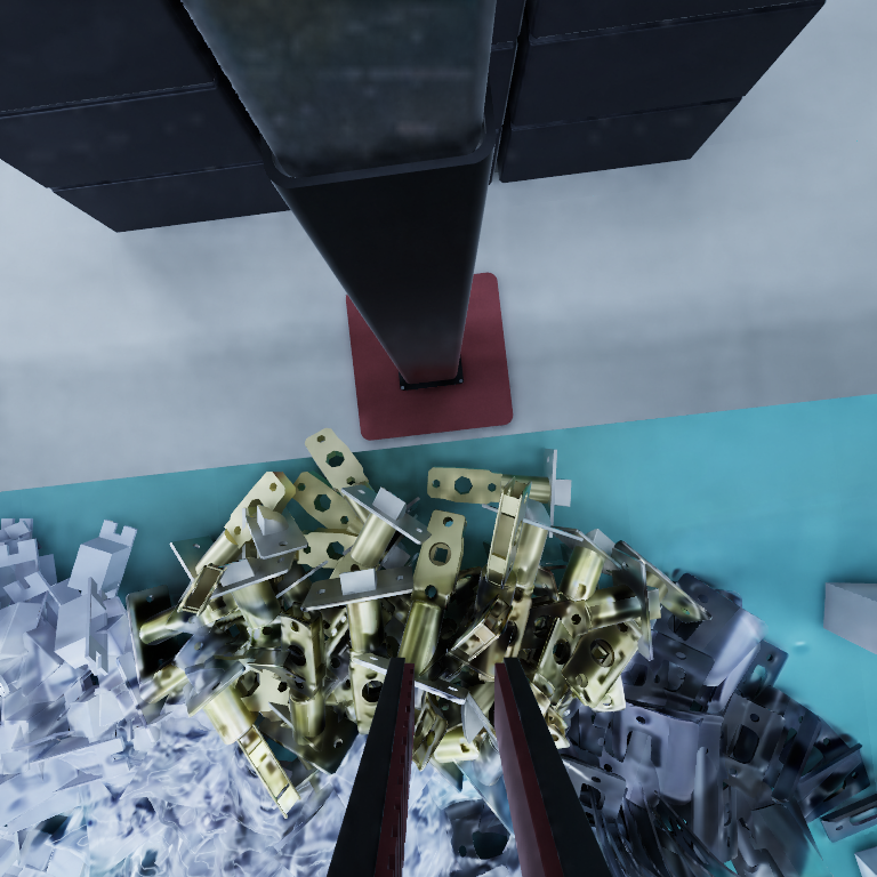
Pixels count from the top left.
Input: camera image wise should i go up or down to be aiming at the grey metal plate near column 613, row 789
A: down
B: up
Output: A
Input: Depth estimate for pixel column 196, row 751, please.
A: 19.9 cm
B: 33.8 cm
Output: A
Input: Lining up with the dark grey strike plate near column 781, row 834 — what's the left/right and up/down move for the gripper?
A: 23.0 cm to the left; 19.5 cm down
B: 23.0 cm to the right; 19.5 cm up
C: 23.0 cm to the right; 19.5 cm down
D: 23.0 cm to the left; 19.5 cm up
Output: C
Input: Work out how much the end effector should move sideways and vertically to point at pixel column 196, row 751.
A: 16.0 cm to the right; 12.4 cm up
B: 16.0 cm to the left; 12.4 cm down
C: 16.0 cm to the left; 12.4 cm up
D: 16.0 cm to the right; 12.4 cm down
Output: B
Input: Break down the path from the hand to pixel column 77, row 729 into its three gripper-frame parts.
A: 24.5 cm to the right; 11.6 cm up; 10.5 cm forward
B: 24.5 cm to the left; 11.6 cm down; 10.5 cm forward
C: 24.5 cm to the right; 11.6 cm down; 10.5 cm forward
D: 24.5 cm to the left; 11.6 cm up; 10.5 cm forward
Output: B
Input: Which way and how far, horizontally and vertically, to line the fingers up with pixel column 774, row 412?
A: 24.7 cm to the left; 9.4 cm up
B: 24.7 cm to the left; 9.4 cm down
C: 24.7 cm to the right; 9.4 cm down
D: 24.7 cm to the right; 9.4 cm up
Output: D
